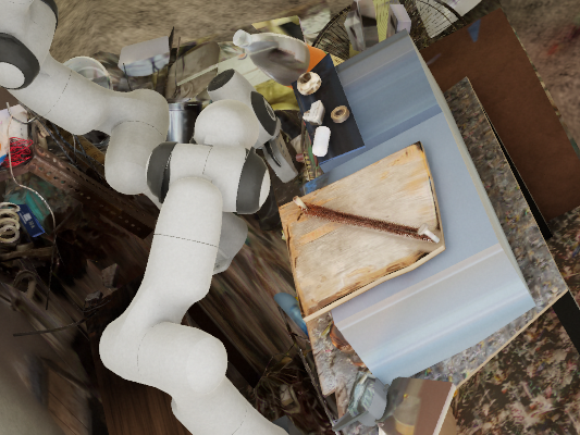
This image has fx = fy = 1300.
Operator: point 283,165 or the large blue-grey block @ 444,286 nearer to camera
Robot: The large blue-grey block @ 444,286
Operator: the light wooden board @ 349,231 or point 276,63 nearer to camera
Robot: The light wooden board @ 349,231
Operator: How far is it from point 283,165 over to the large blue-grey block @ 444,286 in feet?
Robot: About 2.1 feet
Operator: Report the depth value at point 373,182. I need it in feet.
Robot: About 7.8 feet
